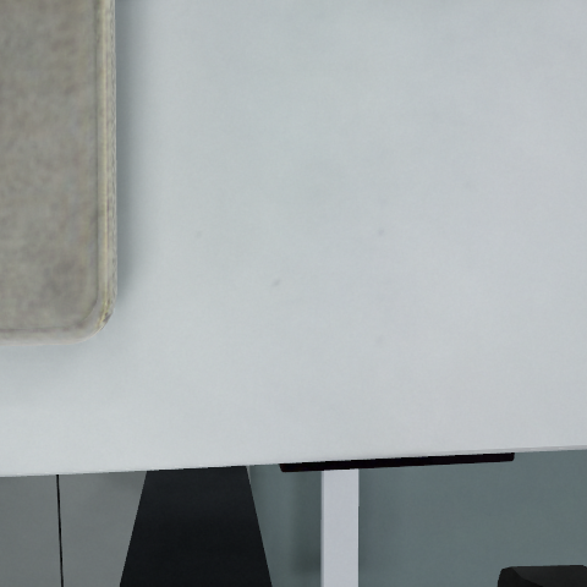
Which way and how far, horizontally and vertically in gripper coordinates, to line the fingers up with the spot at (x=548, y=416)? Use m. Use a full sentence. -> To line the gripper up with the spot at (x=548, y=416) in its own frame, it should move 0.205 meters right and 0.053 meters down.
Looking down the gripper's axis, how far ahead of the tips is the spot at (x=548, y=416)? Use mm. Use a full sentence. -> Measured along the approach axis, the fingertips are short of the spot at (x=548, y=416) by 297 millimeters.
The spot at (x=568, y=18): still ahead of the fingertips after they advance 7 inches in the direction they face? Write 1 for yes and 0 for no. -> 1
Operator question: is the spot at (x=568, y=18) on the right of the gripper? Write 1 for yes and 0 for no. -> 1
